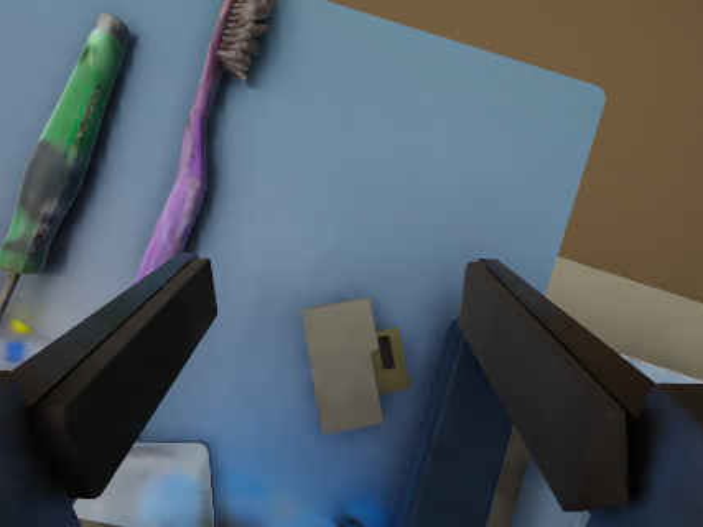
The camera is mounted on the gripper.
range to the beige rectangular block located at (x=333, y=341) - 11.5 centimeters
range to the point at (x=491, y=498) - 10.2 centimeters
range to the green screwdriver located at (x=78, y=102) - 11.0 centimeters
range to the point at (x=611, y=170) - 12.9 centimeters
